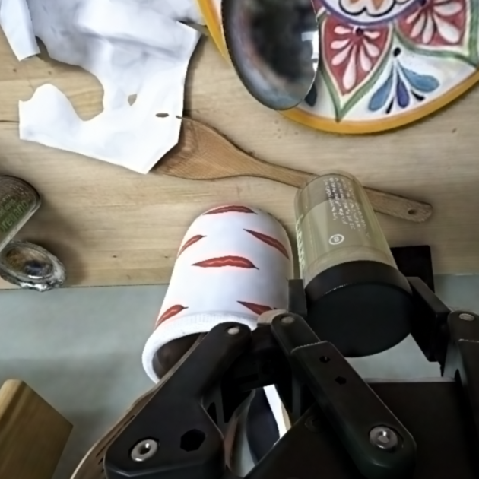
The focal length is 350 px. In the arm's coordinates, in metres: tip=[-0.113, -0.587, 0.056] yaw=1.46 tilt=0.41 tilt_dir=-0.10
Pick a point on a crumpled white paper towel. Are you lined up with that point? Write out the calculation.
Crumpled white paper towel: at (99, 30)
Where the gripper would land: (337, 230)
Gap right in the image ≈ -0.172 m
Gap up in the image ≈ 0.077 m
Image right, in the arm's axes = (cos(yaw), sin(yaw)) = (cos(1.46), sin(1.46)) = (0.111, 0.994)
Image up, in the arm's axes = (-sin(yaw), cos(yaw)) = (-0.994, 0.111)
Move = gap right * image right + gap up * image up = -0.172 * (0.111, 0.994) + 0.077 * (-0.994, 0.111) = (-0.096, -0.162) m
Target = tip + move = (-0.113, -0.587) + (-0.096, -0.162) = (-0.209, -0.749) m
Distance to move = sqrt((-0.096)^2 + (-0.162)^2) = 0.188 m
Lined up (within 0.02 m)? 0.188 >= 0.02, so no
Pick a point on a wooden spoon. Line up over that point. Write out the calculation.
Wooden spoon: at (196, 160)
Where the gripper would land: (337, 230)
Gap right in the image ≈ -0.120 m
Gap up in the image ≈ -0.039 m (measured parallel to the ground, though from here the point appears above the landing spot)
Image right, in the arm's axes = (cos(yaw), sin(yaw)) = (cos(1.46), sin(1.46)) = (0.111, 0.994)
Image up, in the arm's axes = (-sin(yaw), cos(yaw)) = (-0.994, 0.111)
Move = gap right * image right + gap up * image up = -0.120 * (0.111, 0.994) + (-0.039) * (-0.994, 0.111) = (0.025, -0.124) m
Target = tip + move = (-0.113, -0.587) + (0.025, -0.124) = (-0.088, -0.711) m
Distance to move = sqrt(0.025^2 + (-0.124)^2) = 0.126 m
Lined up to begin with (within 0.02 m)? 0.126 >= 0.02, so no
